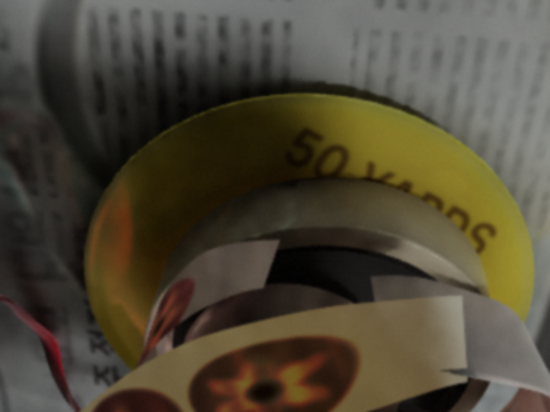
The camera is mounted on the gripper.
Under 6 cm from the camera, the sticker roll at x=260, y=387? No.
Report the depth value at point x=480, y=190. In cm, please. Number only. 18.6
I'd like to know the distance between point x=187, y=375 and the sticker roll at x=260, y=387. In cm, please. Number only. 1.3
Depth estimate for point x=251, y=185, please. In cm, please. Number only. 19.0
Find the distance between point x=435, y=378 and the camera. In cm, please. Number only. 14.0
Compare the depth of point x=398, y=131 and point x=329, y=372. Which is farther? point x=398, y=131
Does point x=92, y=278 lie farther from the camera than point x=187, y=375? Yes.
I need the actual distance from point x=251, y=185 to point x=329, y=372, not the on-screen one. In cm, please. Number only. 6.4
